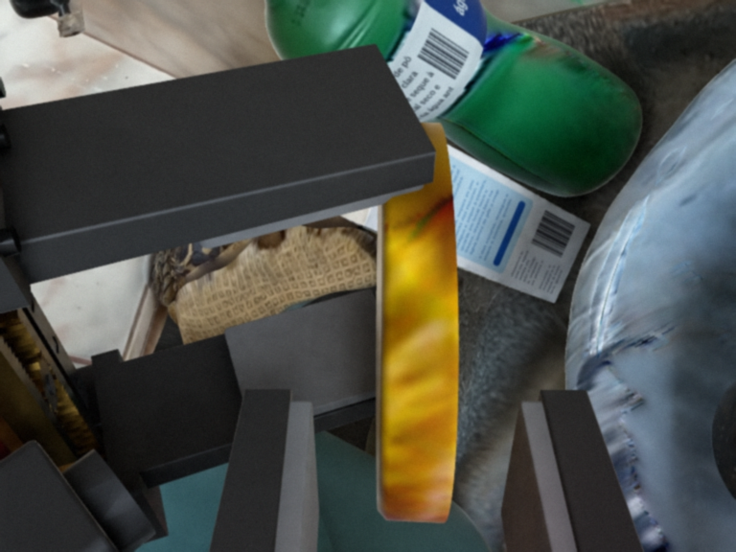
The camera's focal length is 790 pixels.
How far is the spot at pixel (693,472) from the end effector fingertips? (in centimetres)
It's 19.4 centimetres.
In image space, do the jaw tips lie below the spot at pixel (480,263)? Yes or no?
Yes.
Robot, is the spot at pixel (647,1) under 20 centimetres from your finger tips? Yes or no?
No
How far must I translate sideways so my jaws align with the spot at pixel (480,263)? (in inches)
Just about 2.2 inches to the right.
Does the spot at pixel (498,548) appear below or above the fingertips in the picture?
The spot at pixel (498,548) appears below the fingertips in the picture.
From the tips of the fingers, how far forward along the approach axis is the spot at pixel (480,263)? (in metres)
0.279 metres from the fingertips.
